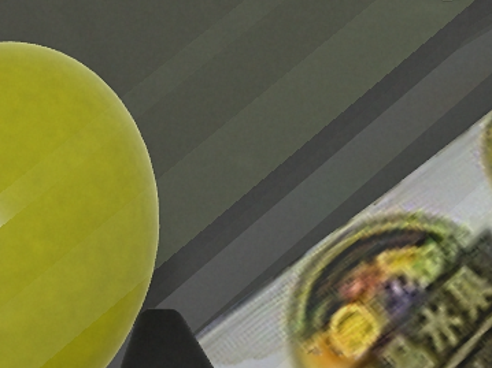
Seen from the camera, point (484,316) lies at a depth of 18.9cm.
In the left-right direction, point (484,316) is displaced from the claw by 6.7cm to the right.
